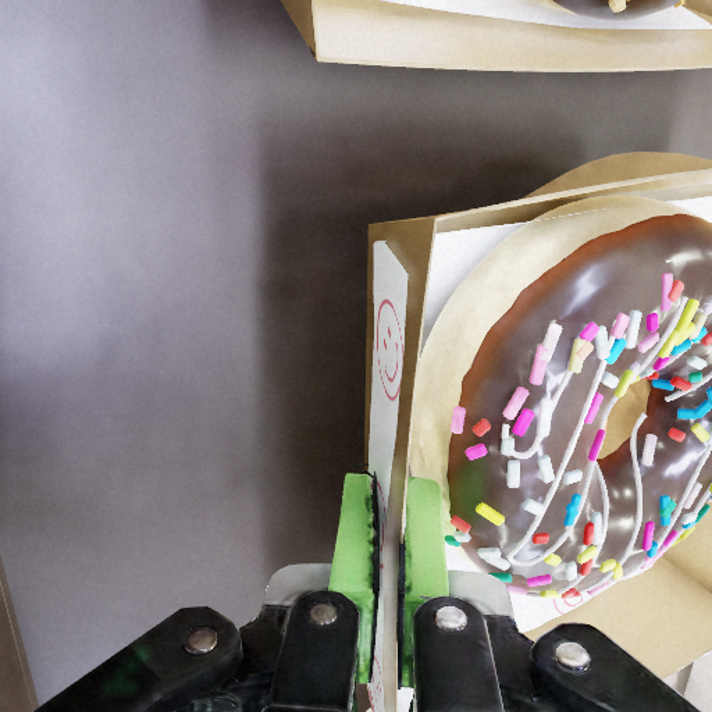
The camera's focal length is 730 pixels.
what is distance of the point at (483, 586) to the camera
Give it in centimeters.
About 13.2 cm
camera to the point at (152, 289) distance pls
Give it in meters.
About 0.150 m
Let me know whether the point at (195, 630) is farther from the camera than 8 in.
No
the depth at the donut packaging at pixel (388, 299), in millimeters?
About 137 mm
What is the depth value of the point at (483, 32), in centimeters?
About 14.4 cm
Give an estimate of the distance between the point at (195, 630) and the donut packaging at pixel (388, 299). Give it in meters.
About 0.066 m
